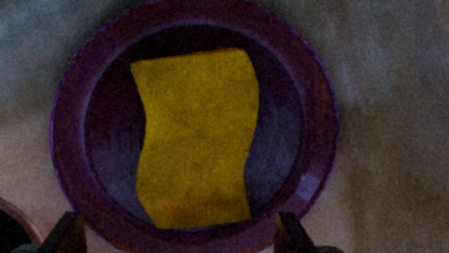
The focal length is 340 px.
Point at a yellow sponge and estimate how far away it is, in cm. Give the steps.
Position in the image: (181, 114)
Edge pixels: (143, 140), (253, 134)
Apparent size = sqrt((253 - 143)^2 + (140 - 134)^2) = 110 px
Physical size: about 6.7 cm
Distance from the camera = focal length * physical size / apparent size = 340 * 6.7 / 110 = 20.7 cm
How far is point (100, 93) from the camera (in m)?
0.213
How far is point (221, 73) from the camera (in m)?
0.198
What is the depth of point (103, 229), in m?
0.228
